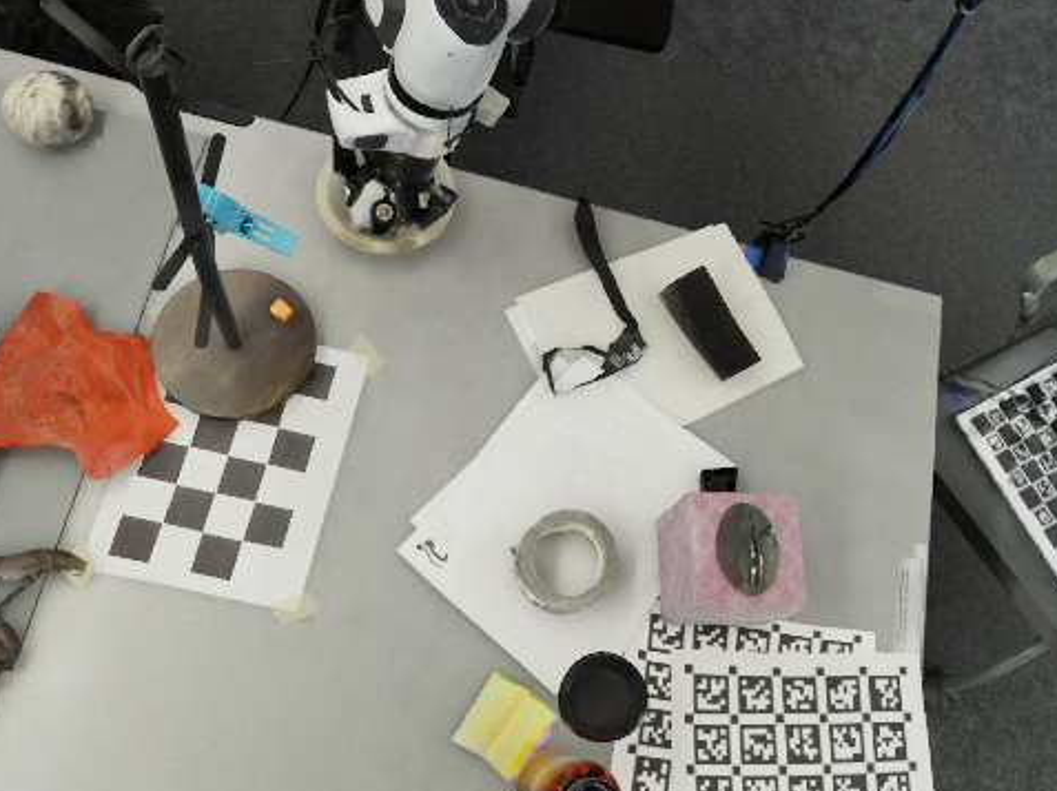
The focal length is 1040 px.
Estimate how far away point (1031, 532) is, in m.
1.46
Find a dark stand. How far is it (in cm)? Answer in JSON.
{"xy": [200, 355], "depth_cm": 110.5}
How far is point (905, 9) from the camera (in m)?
2.49
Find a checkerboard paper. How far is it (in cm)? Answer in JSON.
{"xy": [211, 508], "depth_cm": 106.1}
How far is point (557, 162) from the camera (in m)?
2.15
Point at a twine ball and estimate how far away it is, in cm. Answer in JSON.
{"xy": [34, 105], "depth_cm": 111.4}
